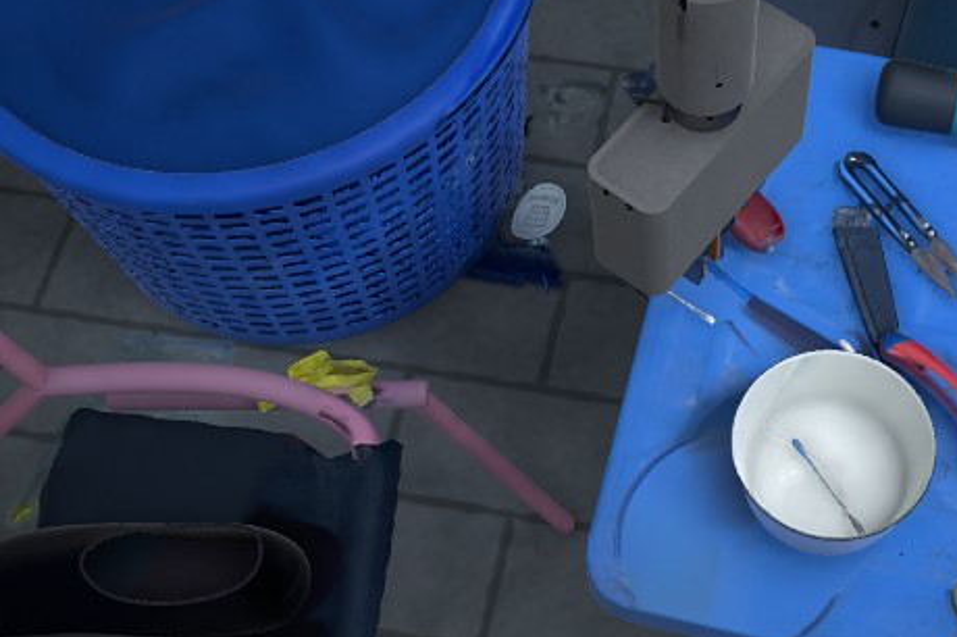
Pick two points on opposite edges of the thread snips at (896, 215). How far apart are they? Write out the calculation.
Physical size ~ 10.6 cm
Edge pixels: (843, 154), (948, 275)
Size in the image = sqrt((948 - 843)**2 + (275 - 154)**2) = 160 px
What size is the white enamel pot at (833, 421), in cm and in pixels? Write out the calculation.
Physical size ~ 11.2 cm
Edge pixels: (758, 376), (901, 520)
Size in the image = sqrt((901 - 758)**2 + (520 - 376)**2) = 203 px
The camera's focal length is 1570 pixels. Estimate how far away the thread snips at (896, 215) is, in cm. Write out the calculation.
Depth = focal length * physical size / size in the image = 1570 * 10.6 / 160 = 104.0 cm
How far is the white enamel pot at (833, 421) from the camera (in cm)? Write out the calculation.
Depth = focal length * physical size / size in the image = 1570 * 11.2 / 203 = 86.6 cm
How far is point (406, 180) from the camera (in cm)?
131.3
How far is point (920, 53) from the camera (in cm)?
125.0
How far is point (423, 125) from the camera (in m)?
1.248
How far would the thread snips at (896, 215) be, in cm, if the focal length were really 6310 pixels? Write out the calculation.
Depth = focal length * physical size / size in the image = 6310 * 10.6 / 160 = 418.0 cm
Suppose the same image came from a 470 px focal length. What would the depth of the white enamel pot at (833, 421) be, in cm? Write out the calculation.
Depth = focal length * physical size / size in the image = 470 * 11.2 / 203 = 25.9 cm
